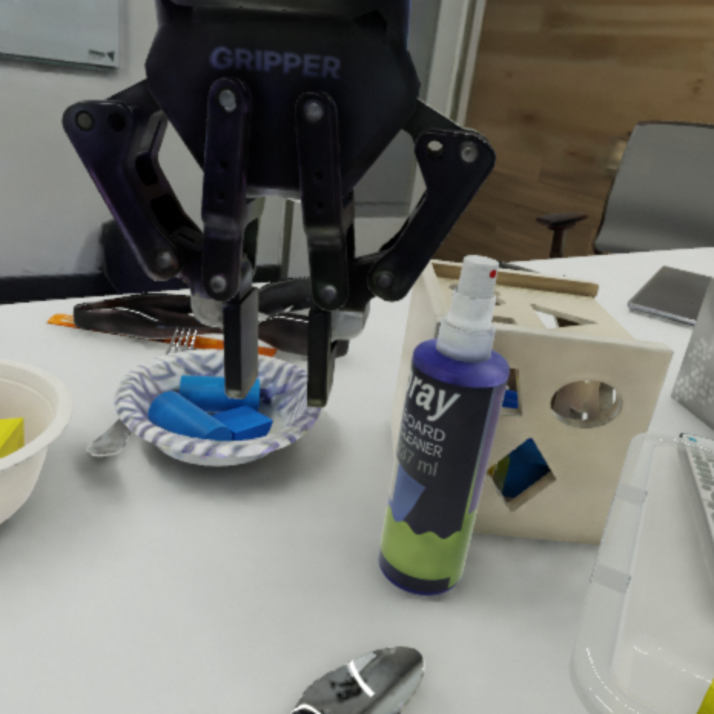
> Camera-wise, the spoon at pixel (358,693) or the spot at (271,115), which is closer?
spot at (271,115)
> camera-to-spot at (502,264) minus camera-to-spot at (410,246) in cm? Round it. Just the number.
79
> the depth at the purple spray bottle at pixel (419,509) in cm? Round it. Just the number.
34
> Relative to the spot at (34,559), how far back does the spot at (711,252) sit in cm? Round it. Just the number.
111
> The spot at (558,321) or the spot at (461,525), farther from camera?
spot at (558,321)
